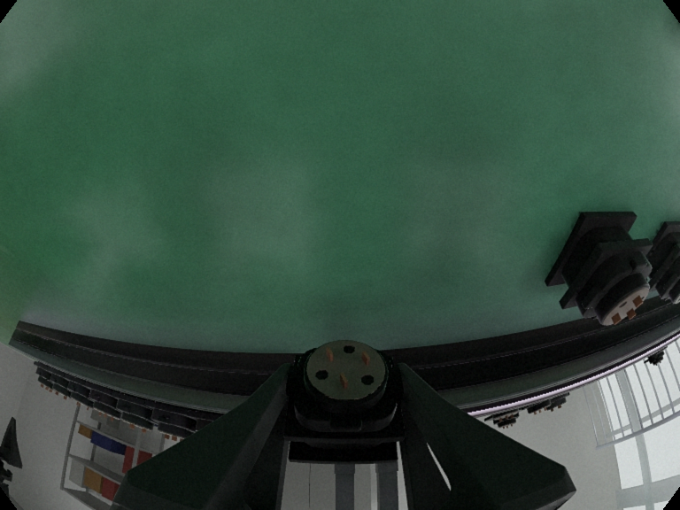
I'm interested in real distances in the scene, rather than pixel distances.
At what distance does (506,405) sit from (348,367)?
0.17 meters

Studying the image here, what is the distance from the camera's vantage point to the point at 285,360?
0.16 m

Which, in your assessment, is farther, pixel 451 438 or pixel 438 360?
pixel 438 360

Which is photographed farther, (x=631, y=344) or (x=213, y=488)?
(x=631, y=344)

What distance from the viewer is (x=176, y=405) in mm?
156

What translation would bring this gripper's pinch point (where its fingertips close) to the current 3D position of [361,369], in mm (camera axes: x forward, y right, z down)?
(-17, 5, -10)

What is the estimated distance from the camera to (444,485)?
6.8cm

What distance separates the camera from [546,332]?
150mm

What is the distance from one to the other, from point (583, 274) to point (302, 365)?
0.12 metres

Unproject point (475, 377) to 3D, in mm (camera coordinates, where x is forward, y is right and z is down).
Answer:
(140, 78, 71)

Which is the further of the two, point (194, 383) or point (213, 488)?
point (194, 383)

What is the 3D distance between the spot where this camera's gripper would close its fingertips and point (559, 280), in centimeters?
11.1

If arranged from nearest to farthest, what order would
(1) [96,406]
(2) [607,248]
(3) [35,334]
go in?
1. (2) [607,248]
2. (1) [96,406]
3. (3) [35,334]

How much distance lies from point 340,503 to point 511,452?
2.057ft

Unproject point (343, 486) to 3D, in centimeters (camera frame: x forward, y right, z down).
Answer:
(46.5, 0.7, 49.6)

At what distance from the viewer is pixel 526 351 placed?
0.14 m

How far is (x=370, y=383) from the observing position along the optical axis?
8.3 centimetres

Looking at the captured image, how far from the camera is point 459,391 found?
5.36 inches

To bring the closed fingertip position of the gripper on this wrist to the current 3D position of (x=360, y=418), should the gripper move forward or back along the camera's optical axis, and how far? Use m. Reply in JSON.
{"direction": "back", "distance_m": 0.026}

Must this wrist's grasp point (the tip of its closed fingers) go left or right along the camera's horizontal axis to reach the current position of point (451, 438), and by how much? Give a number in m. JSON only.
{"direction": "right", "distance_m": 0.023}

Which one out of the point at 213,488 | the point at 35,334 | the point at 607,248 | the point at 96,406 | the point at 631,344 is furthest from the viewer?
the point at 35,334

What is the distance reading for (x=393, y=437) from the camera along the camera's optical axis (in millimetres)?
80

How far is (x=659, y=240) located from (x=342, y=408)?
0.19 metres

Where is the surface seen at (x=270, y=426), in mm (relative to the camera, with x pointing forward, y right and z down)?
(68, -20, 48)

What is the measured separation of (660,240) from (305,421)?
0.21 meters

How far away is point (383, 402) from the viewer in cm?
8.4
